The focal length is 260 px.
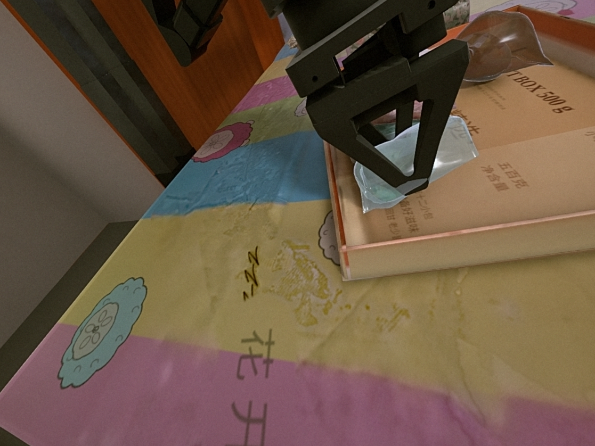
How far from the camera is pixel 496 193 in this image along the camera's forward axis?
0.179m

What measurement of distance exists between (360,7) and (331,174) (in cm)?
10.2

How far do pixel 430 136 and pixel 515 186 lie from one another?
0.305ft

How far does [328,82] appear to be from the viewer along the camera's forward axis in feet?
0.349

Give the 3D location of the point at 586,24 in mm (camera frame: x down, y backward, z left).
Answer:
(-170, -228, -247)

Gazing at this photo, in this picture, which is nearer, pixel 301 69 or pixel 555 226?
pixel 301 69

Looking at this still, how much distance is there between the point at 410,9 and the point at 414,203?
0.423 ft

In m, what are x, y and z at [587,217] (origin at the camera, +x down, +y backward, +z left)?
(-0.002, -0.121, -0.131)

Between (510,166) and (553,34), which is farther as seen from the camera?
(553,34)

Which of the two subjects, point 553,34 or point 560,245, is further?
point 553,34

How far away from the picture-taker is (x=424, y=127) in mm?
132

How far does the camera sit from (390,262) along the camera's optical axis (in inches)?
5.98

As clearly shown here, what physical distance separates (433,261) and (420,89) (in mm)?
92

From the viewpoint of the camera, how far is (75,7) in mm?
577

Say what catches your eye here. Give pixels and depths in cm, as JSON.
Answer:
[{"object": "translucent brown packet", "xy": [497, 34], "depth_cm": 22.9}]

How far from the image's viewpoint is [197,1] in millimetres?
628

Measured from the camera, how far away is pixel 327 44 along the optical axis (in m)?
0.098

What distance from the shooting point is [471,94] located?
0.266m
